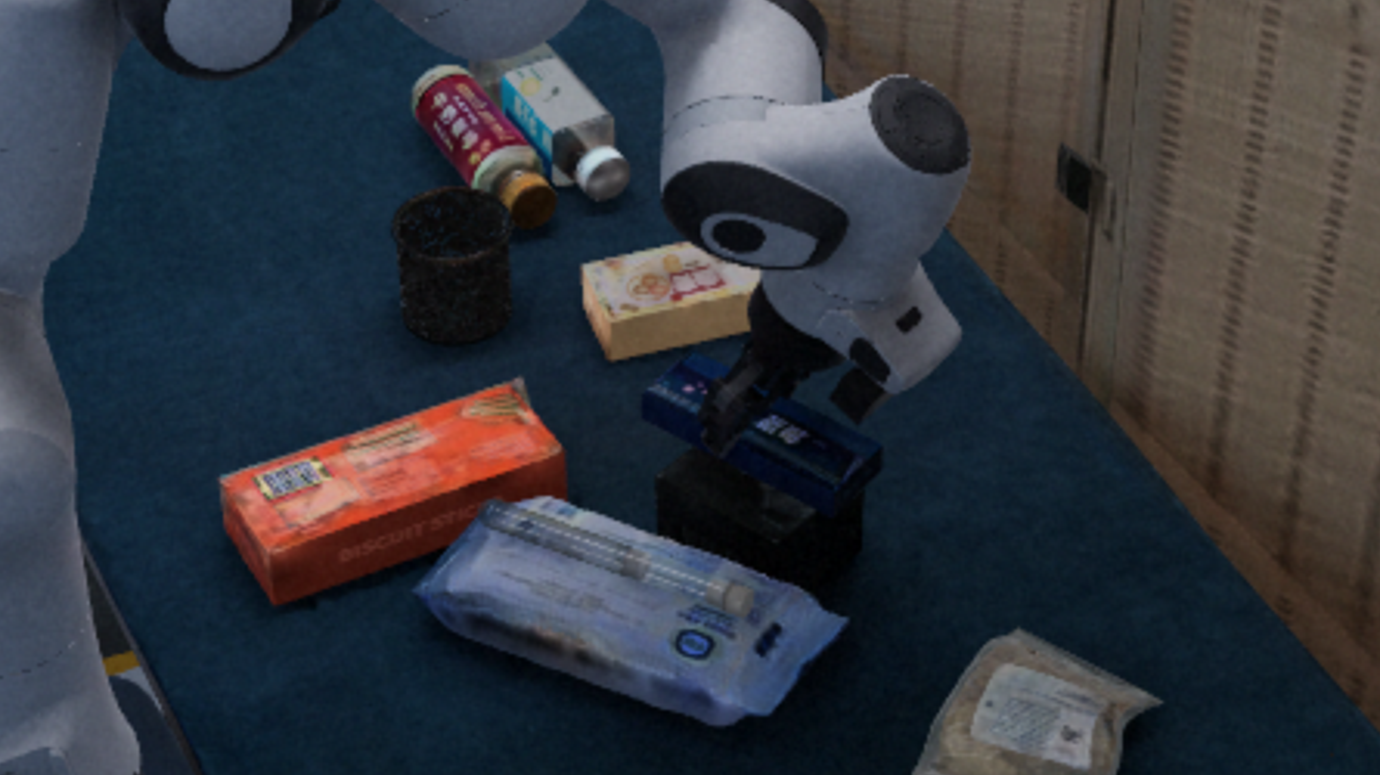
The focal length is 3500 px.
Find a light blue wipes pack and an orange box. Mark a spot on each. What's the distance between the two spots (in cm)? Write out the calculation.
Light blue wipes pack: at (686, 677), depth ≈ 225.5 cm
Orange box: at (364, 519), depth ≈ 237.0 cm
Offset in the image plane ≈ 23.6 cm
Depth offset = 237.0 - 225.5 = 11.5 cm
Total distance = sqrt(offset in the image plane^2 + depth offset^2) = sqrt(23.6^2 + 11.5^2) = 26.3 cm
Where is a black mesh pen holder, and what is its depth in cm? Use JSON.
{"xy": [454, 296], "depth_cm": 255.9}
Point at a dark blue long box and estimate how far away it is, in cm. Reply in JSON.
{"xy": [776, 454], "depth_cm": 229.2}
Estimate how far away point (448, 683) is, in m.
2.32
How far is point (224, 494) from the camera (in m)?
2.40
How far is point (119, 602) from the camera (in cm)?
238.5
